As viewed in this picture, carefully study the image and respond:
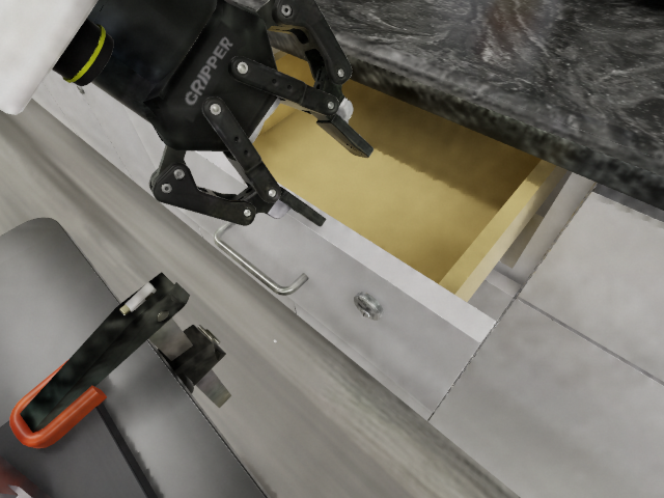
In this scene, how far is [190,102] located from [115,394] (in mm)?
173

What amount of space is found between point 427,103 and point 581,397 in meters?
0.379

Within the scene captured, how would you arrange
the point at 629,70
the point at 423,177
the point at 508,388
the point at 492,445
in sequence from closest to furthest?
the point at 629,70 → the point at 423,177 → the point at 508,388 → the point at 492,445

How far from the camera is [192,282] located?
1231 mm

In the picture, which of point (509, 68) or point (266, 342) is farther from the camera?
point (266, 342)

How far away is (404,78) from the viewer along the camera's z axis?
1.091ft

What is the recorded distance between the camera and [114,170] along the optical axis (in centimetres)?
155.4

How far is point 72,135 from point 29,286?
1.786 m

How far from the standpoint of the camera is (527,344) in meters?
0.468

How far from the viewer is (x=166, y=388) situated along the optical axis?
0.229 m

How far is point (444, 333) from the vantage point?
10.00 inches

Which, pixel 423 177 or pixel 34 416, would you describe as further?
pixel 423 177

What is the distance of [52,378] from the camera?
0.652 feet

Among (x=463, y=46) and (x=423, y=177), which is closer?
(x=463, y=46)

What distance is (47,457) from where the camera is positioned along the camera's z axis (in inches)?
7.75

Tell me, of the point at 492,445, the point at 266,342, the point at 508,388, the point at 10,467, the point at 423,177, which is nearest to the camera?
the point at 10,467

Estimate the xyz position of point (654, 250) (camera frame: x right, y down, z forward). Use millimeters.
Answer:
(235, 1, 299)

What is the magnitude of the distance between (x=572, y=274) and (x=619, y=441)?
0.253 meters

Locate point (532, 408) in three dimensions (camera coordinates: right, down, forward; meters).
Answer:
(0.271, 0.216, 0.549)

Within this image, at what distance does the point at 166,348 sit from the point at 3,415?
0.310 feet

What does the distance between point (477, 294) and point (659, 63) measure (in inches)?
10.30

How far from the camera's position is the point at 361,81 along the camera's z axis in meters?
0.365

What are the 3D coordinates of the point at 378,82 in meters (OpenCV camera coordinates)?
(0.040, -0.148, 0.353)
